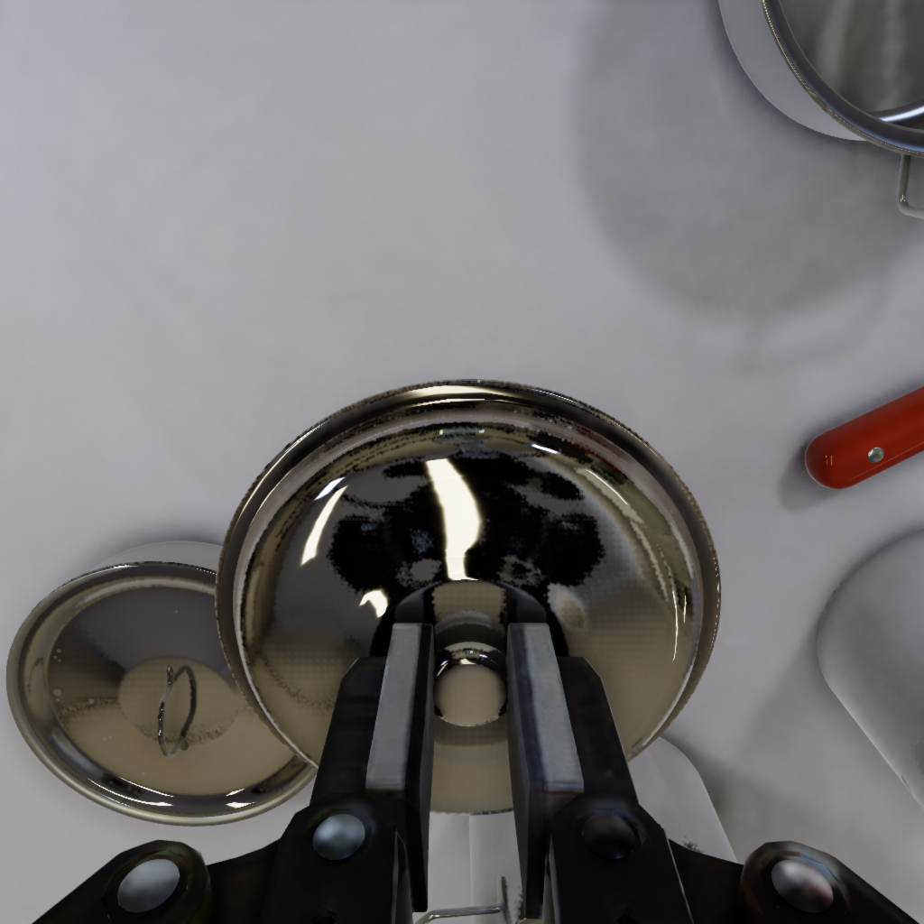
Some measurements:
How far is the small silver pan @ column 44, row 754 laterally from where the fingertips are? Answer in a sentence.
The left/right displacement of the small silver pan @ column 44, row 754 relative to the tool tip is 132 mm to the left.
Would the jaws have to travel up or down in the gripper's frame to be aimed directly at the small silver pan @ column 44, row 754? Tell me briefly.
The gripper should go down.
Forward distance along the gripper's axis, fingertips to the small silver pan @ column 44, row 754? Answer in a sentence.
The gripper's remaining advance to be level with the small silver pan @ column 44, row 754 is 73 mm.
